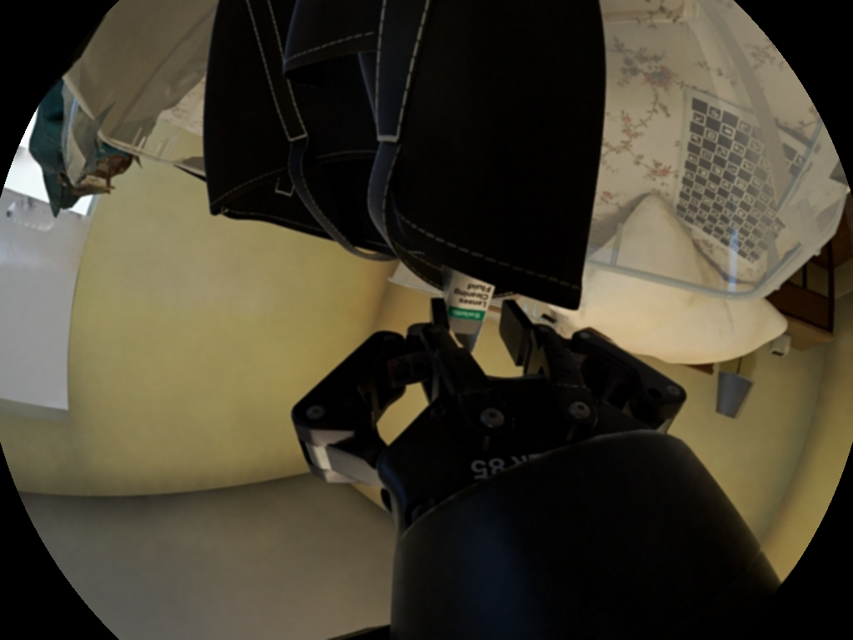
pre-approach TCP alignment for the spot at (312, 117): left by 131 millimeters, up by 149 millimeters
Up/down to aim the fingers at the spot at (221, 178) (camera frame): up
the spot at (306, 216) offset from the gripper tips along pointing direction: 207 millimeters
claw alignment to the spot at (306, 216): left by 163 millimeters, up by 42 millimeters
